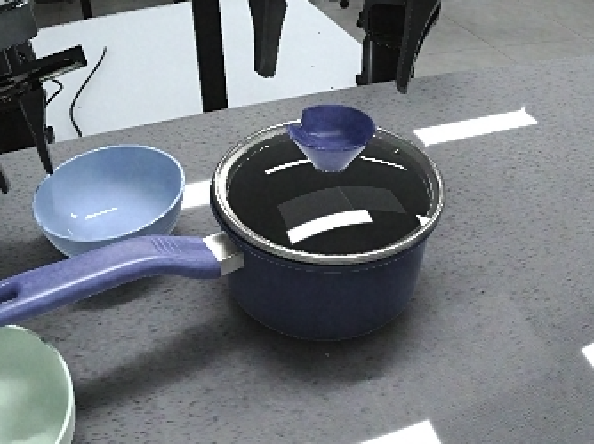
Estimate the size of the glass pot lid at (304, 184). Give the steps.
Real size ≈ 16.6 cm
Opposite edges: (212, 184), (444, 184)
Apparent size = 444 - 212 = 232 px
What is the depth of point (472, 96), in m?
0.654
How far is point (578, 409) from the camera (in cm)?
30.7
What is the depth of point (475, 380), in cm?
34.1
